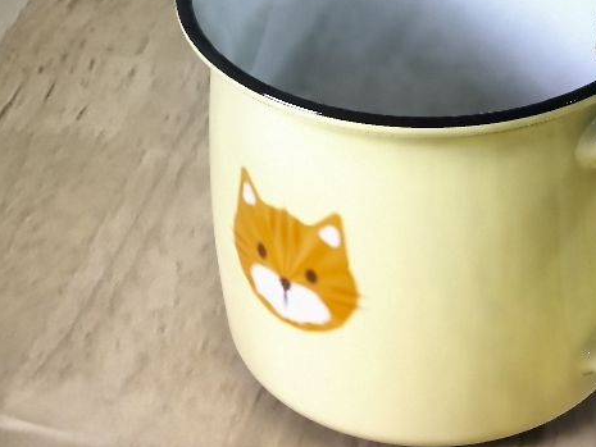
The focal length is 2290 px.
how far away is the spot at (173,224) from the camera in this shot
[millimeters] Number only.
518
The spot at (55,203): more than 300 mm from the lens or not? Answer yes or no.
Yes.
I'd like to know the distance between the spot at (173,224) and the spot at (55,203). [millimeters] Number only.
29
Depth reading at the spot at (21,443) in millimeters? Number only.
462
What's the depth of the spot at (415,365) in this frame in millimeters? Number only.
434
